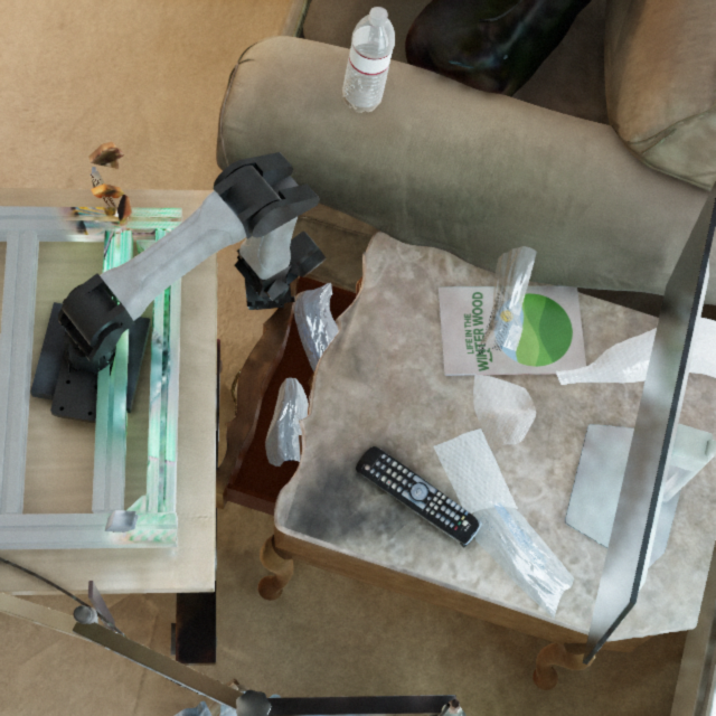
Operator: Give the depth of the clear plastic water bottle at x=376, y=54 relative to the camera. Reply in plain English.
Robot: I'd say 6.7 feet.
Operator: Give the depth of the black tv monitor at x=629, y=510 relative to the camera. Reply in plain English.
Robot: I'd say 6.0 feet.
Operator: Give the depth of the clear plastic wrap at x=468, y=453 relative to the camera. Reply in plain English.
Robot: I'd say 6.9 feet.
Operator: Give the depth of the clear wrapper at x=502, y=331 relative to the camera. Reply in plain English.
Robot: I'd say 7.0 feet.
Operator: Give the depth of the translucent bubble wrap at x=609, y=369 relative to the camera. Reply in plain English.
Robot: I'd say 7.1 feet.
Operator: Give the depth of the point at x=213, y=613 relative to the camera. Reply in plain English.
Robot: I'd say 8.0 feet.
